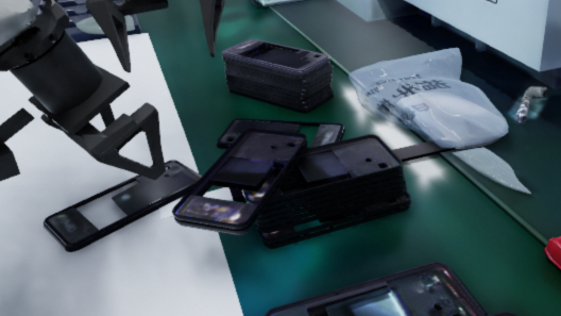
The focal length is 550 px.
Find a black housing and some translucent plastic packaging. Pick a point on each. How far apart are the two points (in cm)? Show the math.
Black housing: at (156, 192), depth ≈ 60.7 cm
Translucent plastic packaging: at (473, 156), depth ≈ 63.6 cm
Difference in the image plane ≈ 35.8 cm
Depth difference = 63.6 − 60.7 = 2.9 cm
Total distance = √(difference in the image plane² + depth difference²) = √(35.8² + 2.9²) = 35.9 cm
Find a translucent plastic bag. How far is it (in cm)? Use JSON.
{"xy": [408, 102], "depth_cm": 69.3}
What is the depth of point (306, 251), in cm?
52.7
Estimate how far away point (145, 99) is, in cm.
84.2
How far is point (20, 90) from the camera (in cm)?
89.4
